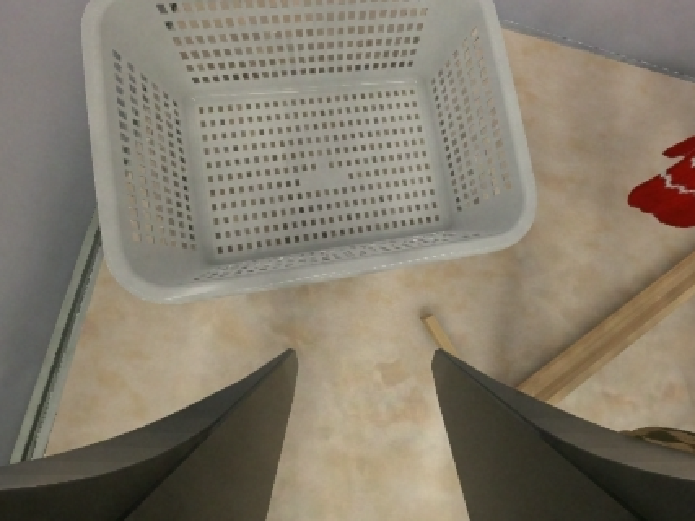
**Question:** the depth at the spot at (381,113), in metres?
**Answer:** Roughly 0.376 metres.

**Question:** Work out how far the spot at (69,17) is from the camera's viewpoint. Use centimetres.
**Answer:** Roughly 31.9 centimetres from the viewpoint.

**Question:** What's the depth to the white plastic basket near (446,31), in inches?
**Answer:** About 12.7 inches from the camera.

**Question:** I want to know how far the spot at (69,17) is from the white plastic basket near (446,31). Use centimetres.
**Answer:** 37.9 centimetres

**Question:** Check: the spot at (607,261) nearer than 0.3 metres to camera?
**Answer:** no

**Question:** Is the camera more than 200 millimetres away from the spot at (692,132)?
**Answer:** yes

